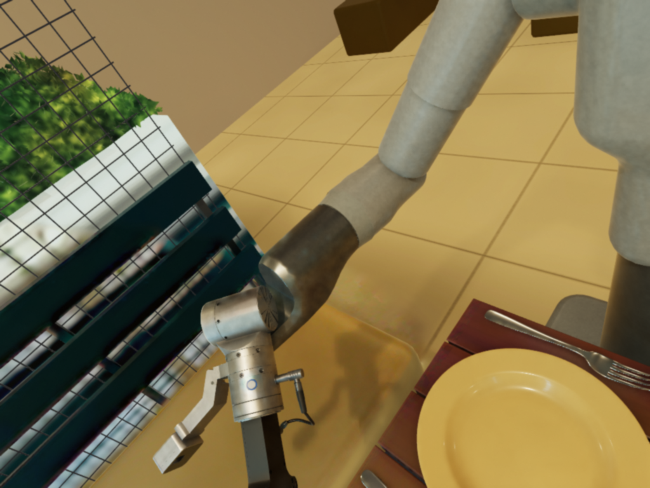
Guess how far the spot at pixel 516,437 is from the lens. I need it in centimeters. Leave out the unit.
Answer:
44
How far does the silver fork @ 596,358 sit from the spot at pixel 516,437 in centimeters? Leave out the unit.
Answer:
14
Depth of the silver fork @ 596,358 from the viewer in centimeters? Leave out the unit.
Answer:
46
